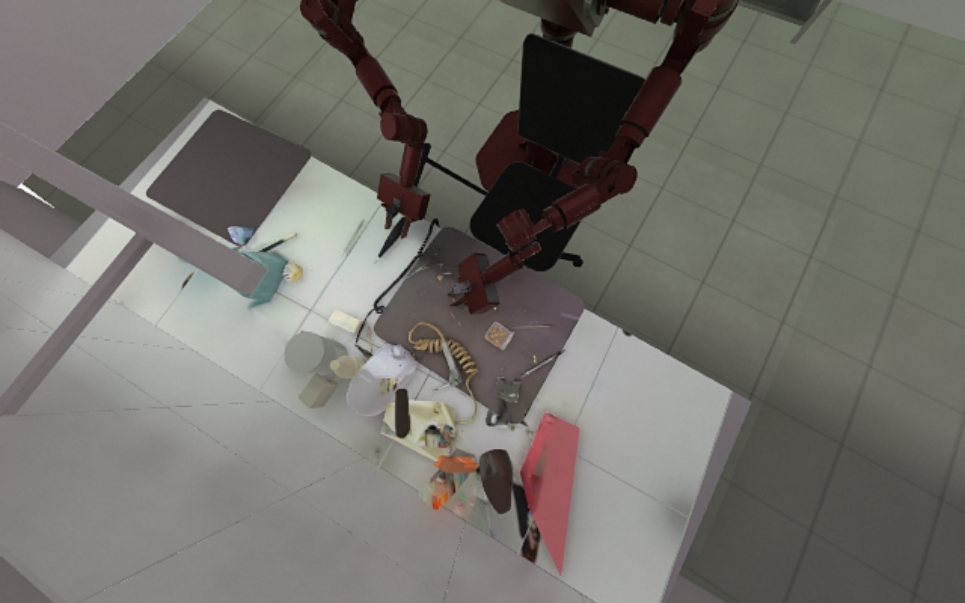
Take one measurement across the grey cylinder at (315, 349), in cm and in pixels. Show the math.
Actual size ~ 9.2 cm
Edge pixels: (314, 373), (317, 334)
Apparent size = sqrt((317 - 314)**2 + (373 - 334)**2) = 39 px
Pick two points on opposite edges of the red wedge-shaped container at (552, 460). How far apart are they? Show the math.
Actual size ~ 11.4 cm
Edge pixels: (523, 489), (571, 495)
Apparent size = sqrt((571 - 523)**2 + (495 - 489)**2) = 48 px
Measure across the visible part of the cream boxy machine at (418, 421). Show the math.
Actual size ~ 11.4 cm
Edge pixels: (415, 450), (421, 401)
Apparent size = sqrt((421 - 415)**2 + (450 - 401)**2) = 49 px
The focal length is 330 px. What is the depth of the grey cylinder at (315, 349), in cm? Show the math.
Depth = focal length * actual size / apparent size = 330 * 9.2 / 39 = 77.8 cm
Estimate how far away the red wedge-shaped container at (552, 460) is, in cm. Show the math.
Depth = focal length * actual size / apparent size = 330 * 11.4 / 48 = 78.4 cm
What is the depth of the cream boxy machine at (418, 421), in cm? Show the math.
Depth = focal length * actual size / apparent size = 330 * 11.4 / 49 = 76.8 cm
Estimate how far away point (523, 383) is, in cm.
86.9
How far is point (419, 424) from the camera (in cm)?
78.9
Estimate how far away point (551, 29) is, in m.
1.00
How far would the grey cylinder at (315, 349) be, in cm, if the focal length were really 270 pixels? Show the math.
Depth = focal length * actual size / apparent size = 270 * 9.2 / 39 = 63.7 cm
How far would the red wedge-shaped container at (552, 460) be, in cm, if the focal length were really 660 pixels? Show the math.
Depth = focal length * actual size / apparent size = 660 * 11.4 / 48 = 156.8 cm
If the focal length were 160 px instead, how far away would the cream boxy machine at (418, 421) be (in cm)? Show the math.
Depth = focal length * actual size / apparent size = 160 * 11.4 / 49 = 37.2 cm
